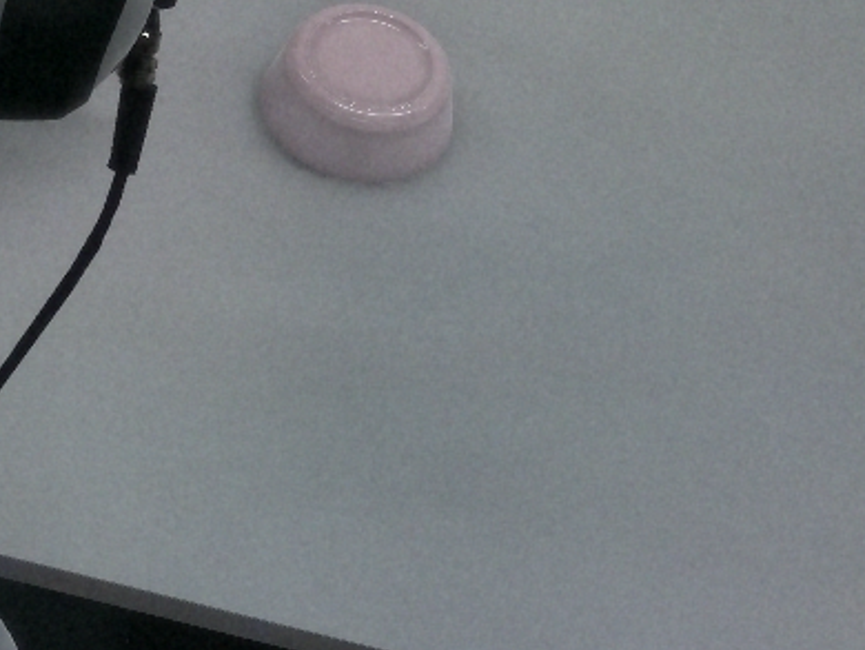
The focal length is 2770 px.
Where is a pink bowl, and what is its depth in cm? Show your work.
Pixel: (336, 80)
Edges: (261, 93), (451, 93)
Size in the image = 451 - 261 = 190 px
Real size ≈ 11.6 cm
Distance = focal length × real size / size in the image = 2770 × 11.6 / 190 = 169.1 cm
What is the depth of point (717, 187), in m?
1.709
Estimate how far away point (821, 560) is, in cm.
154.7
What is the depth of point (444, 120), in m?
1.680
